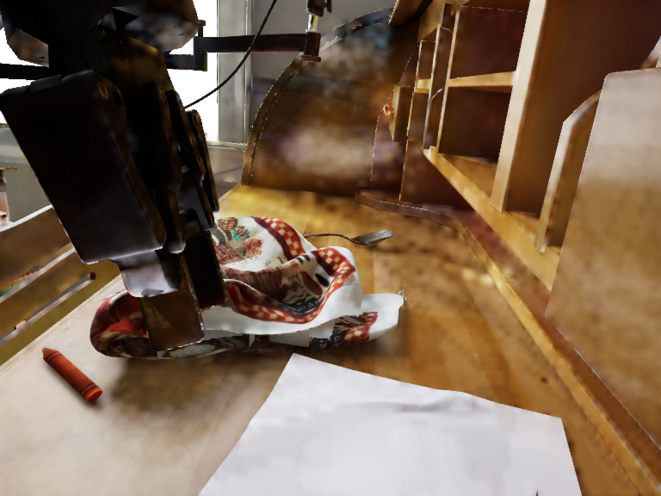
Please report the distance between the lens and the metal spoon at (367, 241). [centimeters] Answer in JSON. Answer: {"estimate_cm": 73.1}
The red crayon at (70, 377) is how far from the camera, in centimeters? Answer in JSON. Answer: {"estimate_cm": 35.1}
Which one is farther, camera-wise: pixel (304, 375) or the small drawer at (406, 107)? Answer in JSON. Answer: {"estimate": "small drawer at (406, 107)"}
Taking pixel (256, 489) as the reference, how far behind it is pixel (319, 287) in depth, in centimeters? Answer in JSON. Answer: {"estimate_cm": 22.1}
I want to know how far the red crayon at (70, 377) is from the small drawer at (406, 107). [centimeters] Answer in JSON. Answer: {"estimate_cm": 55.4}
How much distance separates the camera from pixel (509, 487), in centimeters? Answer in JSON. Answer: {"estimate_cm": 28.8}
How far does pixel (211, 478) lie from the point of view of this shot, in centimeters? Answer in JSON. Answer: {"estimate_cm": 27.8}
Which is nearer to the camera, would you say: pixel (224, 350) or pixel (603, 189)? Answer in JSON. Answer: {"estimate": "pixel (603, 189)"}
